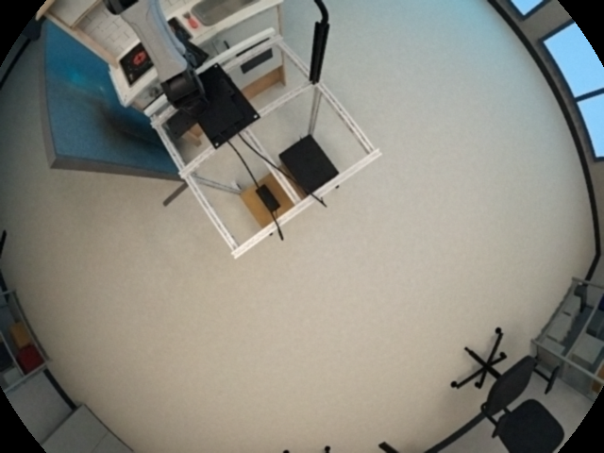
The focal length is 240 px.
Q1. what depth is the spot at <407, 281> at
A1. 132 cm.

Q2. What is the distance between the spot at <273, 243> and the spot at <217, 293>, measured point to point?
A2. 46 cm.

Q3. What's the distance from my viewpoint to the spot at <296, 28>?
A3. 119 cm.

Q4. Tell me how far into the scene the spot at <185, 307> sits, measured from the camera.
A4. 130 cm.

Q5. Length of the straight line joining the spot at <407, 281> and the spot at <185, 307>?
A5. 139 cm.

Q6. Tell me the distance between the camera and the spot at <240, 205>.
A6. 127 cm.

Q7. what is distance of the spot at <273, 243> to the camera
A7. 129 cm.

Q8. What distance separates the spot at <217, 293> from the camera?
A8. 130 cm.

